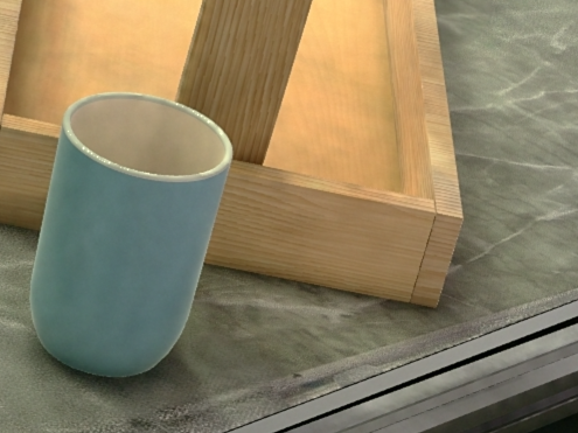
estimated depth of the light blue mug at 98,276:
1.2 m
point 266,85 depth value:
1.3 m
point 20,222 depth (from camera):
1.3 m
camera range to point 93,260:
1.2 m
point 552,236 distance to camera:
1.4 m
depth at point 113,120:
1.2 m
